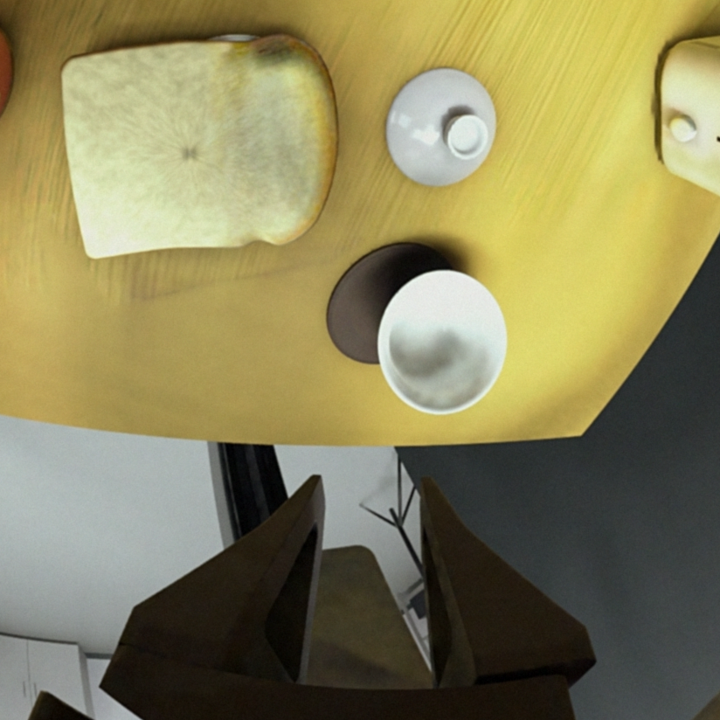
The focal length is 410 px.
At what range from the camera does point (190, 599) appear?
0.06 m

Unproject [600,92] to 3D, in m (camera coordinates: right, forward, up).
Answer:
(0.175, 0.218, 0.196)

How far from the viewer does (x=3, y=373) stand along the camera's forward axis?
8.11 inches

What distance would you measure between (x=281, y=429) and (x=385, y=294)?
0.14 meters

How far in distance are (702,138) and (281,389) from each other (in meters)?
0.39

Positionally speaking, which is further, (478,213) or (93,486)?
(93,486)

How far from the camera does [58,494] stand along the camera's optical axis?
50.23 inches

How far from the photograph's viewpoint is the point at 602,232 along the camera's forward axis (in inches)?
12.25

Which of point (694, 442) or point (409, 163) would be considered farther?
point (694, 442)

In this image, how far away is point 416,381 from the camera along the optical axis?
27.2 cm

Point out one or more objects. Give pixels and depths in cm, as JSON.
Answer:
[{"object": "bread slice", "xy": [148, 109], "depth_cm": 13.0}, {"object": "white teacup lid", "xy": [439, 109], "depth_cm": 18.8}]

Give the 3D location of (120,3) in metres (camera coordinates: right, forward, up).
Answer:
(-0.117, 0.115, 0.159)

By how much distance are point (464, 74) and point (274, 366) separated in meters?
0.23

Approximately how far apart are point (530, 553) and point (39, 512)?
6.147ft

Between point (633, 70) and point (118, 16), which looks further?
point (633, 70)

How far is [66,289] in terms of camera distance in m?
0.20

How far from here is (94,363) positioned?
0.23m

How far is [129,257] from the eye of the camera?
19.9 centimetres
